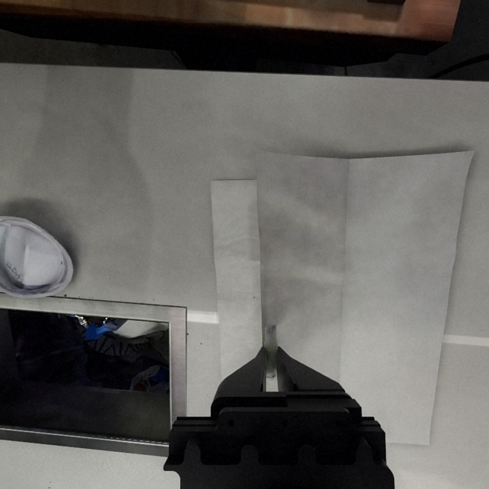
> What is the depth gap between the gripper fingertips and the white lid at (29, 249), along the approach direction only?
0.036 meters.
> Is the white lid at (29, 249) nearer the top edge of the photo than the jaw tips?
Yes.
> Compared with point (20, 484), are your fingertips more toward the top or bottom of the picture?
Top.
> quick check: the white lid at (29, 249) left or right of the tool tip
Left.
